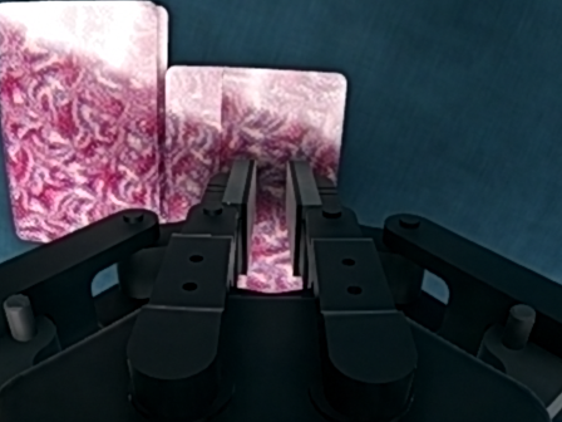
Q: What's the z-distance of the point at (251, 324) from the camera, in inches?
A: Around 3.2 inches.
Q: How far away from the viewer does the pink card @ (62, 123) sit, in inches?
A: Close to 5.8 inches.
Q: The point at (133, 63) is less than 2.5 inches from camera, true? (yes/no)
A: no
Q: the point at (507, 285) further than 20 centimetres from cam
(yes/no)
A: no
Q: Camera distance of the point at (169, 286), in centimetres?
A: Somewhere near 7.9 centimetres.
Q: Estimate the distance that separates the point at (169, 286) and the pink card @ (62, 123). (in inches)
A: About 3.8 inches apart.
